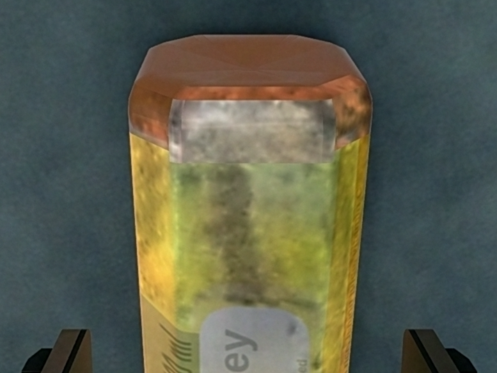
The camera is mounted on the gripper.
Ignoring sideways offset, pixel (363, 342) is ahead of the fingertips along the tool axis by 61 mm.
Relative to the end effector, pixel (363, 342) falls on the right.
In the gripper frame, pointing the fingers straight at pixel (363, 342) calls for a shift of 48 mm to the right and 34 mm down.
